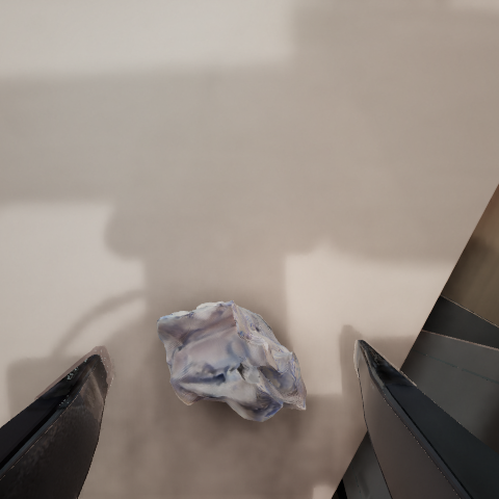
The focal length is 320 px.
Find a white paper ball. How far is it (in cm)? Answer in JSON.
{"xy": [200, 368], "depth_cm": 9.5}
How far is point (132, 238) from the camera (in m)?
0.121
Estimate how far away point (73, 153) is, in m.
0.121
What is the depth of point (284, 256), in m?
0.123
